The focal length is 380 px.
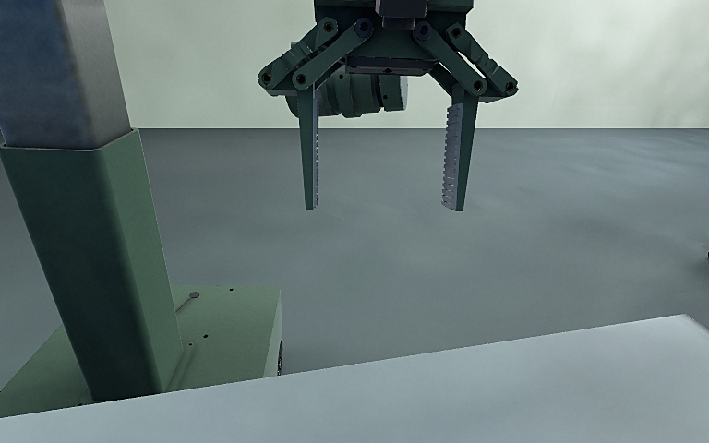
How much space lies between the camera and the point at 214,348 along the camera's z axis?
3.060ft

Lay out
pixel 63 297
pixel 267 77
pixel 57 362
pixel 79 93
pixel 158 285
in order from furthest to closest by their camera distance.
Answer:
pixel 57 362
pixel 158 285
pixel 63 297
pixel 79 93
pixel 267 77

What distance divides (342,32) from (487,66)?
89 mm

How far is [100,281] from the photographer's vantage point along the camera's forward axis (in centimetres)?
64.5

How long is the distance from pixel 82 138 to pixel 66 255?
20.6cm

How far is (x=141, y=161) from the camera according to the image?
67.6cm

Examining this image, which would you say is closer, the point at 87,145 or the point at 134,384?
the point at 87,145

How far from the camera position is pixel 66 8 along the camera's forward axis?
486 millimetres

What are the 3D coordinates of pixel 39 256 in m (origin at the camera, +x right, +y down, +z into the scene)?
(-0.515, 0.057, 0.618)

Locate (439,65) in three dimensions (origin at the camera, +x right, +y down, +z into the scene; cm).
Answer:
(5.7, -10.4, 25.2)

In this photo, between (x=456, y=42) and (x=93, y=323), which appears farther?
(x=93, y=323)

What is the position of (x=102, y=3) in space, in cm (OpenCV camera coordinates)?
(-37.6, -32.6, 56.5)

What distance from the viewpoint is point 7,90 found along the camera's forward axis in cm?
51.1

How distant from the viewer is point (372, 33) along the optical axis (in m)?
0.227

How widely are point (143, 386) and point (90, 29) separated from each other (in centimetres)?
64.8

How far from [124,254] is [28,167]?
0.180 meters

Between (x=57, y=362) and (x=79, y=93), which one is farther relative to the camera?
(x=57, y=362)

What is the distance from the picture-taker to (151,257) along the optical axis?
72.6cm

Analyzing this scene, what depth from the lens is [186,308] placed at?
105.4cm

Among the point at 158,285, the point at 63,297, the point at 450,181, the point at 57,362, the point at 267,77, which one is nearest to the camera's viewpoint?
the point at 267,77

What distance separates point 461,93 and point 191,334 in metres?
0.952

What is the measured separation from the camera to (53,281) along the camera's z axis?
2.102ft

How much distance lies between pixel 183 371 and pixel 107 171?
1.658ft
